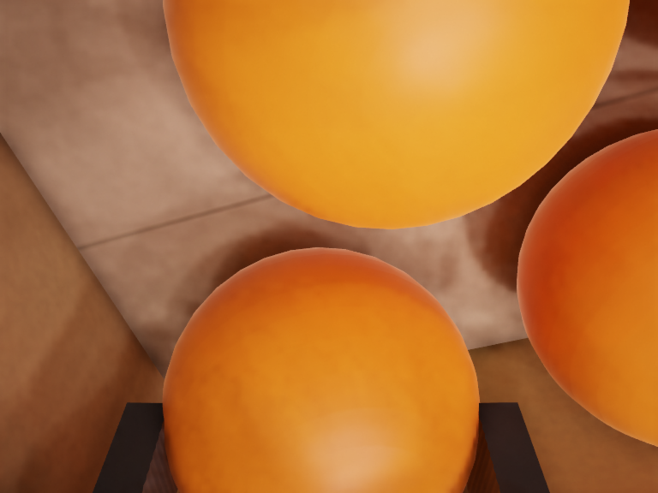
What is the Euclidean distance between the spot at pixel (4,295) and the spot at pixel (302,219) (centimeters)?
~6.6 centimeters

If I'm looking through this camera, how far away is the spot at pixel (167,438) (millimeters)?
~94 millimeters

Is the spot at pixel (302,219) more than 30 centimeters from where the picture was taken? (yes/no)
no

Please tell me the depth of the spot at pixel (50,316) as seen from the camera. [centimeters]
~12.3 centimeters

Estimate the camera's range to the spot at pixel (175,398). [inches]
~3.6 inches

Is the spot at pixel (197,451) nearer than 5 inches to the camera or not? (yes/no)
yes

